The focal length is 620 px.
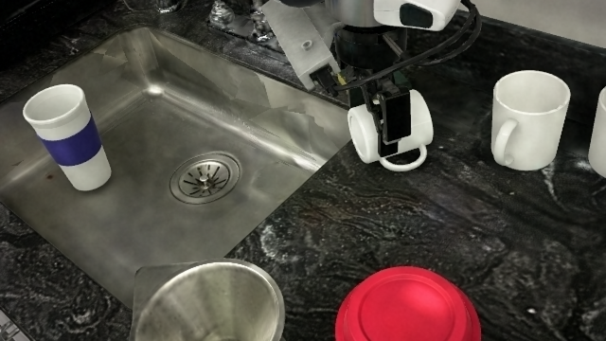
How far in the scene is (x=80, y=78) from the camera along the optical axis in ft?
3.508

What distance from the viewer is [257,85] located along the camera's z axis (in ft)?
3.161

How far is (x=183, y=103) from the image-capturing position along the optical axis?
45.11 inches

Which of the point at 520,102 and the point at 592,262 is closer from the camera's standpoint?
the point at 592,262

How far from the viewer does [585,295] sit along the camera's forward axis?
595mm

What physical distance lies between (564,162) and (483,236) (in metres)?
0.150

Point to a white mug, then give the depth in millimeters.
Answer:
(538, 127), 670 millimeters

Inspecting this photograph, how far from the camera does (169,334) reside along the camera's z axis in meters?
0.455

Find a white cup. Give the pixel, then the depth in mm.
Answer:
[78,153], 955 mm

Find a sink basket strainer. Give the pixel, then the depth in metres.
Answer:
(207, 175), 1.039 metres

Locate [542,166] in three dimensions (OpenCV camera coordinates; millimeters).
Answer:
(274, -5, 715)

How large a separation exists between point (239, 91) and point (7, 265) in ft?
1.449

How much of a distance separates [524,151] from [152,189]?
1.908 ft

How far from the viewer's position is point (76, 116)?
0.920 m

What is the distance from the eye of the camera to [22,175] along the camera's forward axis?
104.9 cm

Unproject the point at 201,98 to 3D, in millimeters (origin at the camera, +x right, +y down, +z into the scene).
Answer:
(-181, -129, 1106)

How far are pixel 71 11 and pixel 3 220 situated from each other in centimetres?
45.6

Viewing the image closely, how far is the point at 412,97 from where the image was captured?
736 mm

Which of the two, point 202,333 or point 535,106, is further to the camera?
point 535,106
